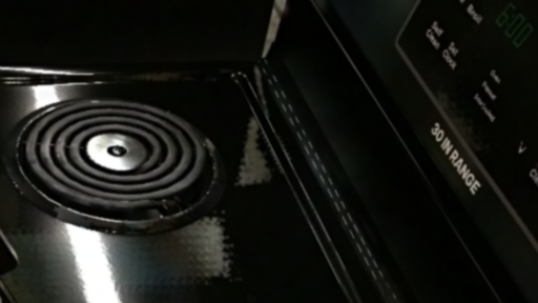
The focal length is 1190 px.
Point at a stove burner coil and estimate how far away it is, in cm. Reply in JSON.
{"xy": [127, 174], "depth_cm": 95.4}
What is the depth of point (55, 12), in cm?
109.8
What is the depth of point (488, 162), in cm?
69.6
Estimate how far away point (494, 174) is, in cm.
68.9
